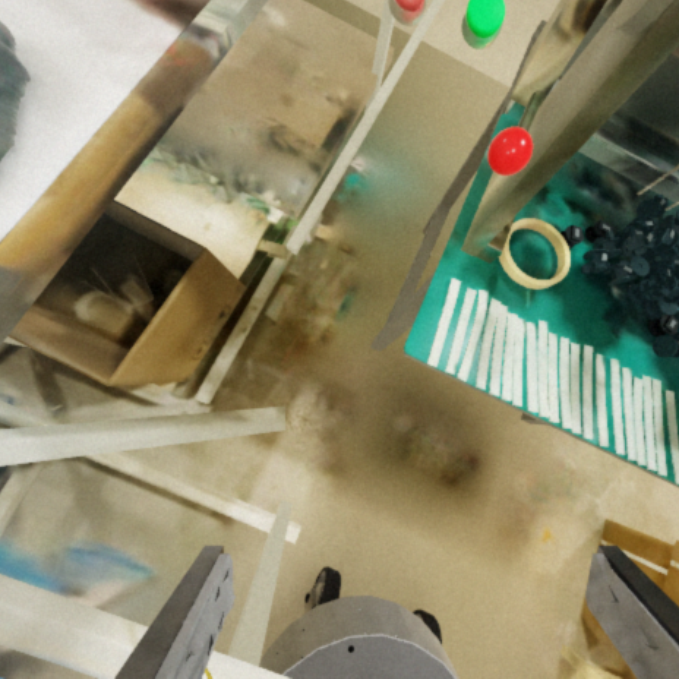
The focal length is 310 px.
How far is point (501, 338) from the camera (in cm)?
40.9
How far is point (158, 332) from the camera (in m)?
0.630
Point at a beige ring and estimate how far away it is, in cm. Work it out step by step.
Position in the image: (556, 239)
Endpoints: (506, 240), (567, 270)
Span in the image = sqrt((567 - 506)**2 + (270 - 240)**2) = 68 px
Actual span ~ 9.6 cm
Depth = focal length * actual span / span in the image = 310 * 9.6 / 68 = 43.8 cm
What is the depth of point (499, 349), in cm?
40.5
